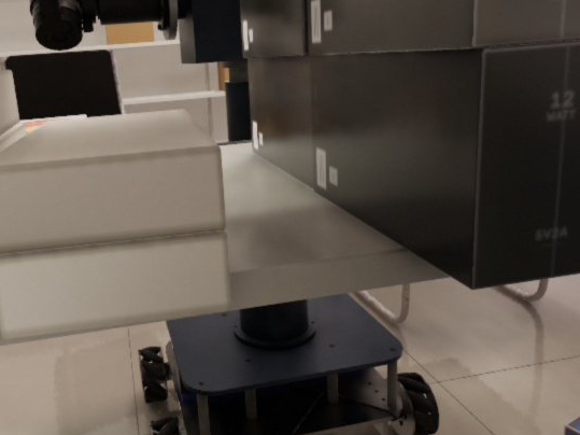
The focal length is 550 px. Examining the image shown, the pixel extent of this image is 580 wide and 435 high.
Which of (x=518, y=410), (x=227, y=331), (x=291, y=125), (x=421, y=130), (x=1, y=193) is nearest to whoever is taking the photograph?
(x=1, y=193)

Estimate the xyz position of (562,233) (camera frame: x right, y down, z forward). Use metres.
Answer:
(0.114, 0.006, 0.258)

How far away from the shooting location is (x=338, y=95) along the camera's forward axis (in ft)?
1.159

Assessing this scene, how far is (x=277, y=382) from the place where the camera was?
1.105 metres

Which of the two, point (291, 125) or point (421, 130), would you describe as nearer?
point (421, 130)

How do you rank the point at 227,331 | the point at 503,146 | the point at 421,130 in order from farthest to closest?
the point at 227,331, the point at 421,130, the point at 503,146

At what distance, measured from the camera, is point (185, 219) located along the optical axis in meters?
0.217

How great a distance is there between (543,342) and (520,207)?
169.1 centimetres

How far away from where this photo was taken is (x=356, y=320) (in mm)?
1342

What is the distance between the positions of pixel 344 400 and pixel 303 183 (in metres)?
0.938

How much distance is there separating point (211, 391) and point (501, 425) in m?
0.739

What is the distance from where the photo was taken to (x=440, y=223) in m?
0.266

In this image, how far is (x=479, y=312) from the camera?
6.419 ft

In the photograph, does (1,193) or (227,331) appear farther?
(227,331)

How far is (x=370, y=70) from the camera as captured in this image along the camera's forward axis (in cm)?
30.8

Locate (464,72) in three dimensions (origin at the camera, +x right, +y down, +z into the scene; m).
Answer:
(0.069, -0.059, 0.234)

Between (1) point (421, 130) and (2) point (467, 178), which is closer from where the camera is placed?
(2) point (467, 178)

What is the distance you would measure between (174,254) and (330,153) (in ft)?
0.605

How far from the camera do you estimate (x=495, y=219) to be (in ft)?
0.804

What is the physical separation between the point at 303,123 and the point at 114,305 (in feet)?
0.812

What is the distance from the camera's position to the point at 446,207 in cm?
26.0

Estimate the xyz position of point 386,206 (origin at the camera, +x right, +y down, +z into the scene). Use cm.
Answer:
(5.1, -0.7, 31.3)

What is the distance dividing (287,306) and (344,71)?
2.983ft
